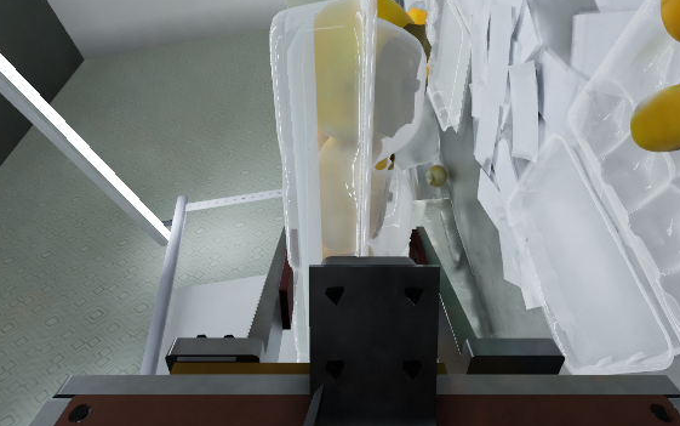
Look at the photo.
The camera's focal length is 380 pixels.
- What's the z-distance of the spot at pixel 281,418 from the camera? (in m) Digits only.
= 0.08
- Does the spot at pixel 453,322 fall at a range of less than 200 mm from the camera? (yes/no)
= Yes.
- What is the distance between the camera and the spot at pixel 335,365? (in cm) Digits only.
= 8
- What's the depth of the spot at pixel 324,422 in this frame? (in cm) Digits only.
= 8
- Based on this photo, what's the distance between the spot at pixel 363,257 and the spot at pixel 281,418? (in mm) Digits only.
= 41
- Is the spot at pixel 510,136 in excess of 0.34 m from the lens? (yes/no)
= Yes.
